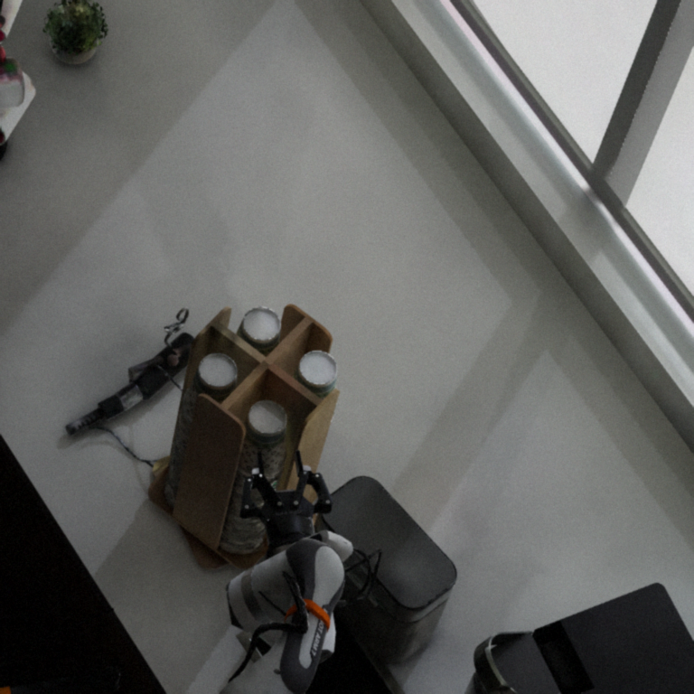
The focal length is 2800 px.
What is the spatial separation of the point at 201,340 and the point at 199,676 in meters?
0.583

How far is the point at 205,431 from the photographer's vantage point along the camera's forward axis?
4.357m

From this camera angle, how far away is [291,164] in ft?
16.630

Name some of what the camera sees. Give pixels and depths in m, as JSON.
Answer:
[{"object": "gadget", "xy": [178, 350], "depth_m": 4.784}, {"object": "small plant", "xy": [79, 42], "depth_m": 5.038}]

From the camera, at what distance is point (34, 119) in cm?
503.8

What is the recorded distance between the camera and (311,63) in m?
5.186

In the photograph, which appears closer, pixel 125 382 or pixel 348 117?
pixel 125 382

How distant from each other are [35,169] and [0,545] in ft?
2.252

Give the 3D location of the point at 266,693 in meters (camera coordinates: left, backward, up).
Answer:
(0.111, -3.834, -0.475)

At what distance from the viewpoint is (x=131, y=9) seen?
17.023 ft

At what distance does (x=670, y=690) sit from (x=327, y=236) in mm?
1145

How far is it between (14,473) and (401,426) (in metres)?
0.669

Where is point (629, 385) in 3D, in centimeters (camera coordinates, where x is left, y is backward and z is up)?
(-49.9, -494.1, -6.8)

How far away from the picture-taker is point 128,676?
4.716m

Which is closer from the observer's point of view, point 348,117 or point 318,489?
point 318,489

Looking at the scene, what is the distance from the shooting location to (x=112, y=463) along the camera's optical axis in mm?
4720

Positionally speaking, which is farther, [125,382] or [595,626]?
[125,382]

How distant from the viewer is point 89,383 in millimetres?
4788
